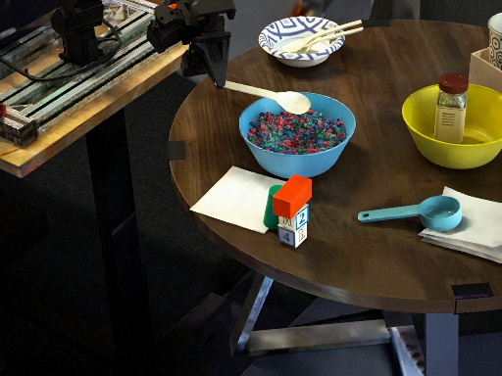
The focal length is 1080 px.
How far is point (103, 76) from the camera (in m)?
2.09
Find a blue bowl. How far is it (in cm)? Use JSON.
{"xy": [282, 161], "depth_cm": 157.1}
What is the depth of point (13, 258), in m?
2.89
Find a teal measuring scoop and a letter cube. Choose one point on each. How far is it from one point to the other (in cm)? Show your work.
Teal measuring scoop: pixel (440, 213), depth ≈ 153.3 cm
Letter cube: pixel (292, 240), depth ≈ 148.4 cm
Offset in the image plane ≈ 21.4 cm
Depth offset = 153.3 − 148.4 = 4.9 cm
Straight-line distance = √(offset in the image plane² + depth offset²) = √(21.4² + 4.9²) = 22.0 cm
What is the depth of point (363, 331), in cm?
195.2
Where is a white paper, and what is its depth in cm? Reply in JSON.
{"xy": [235, 202], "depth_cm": 157.3}
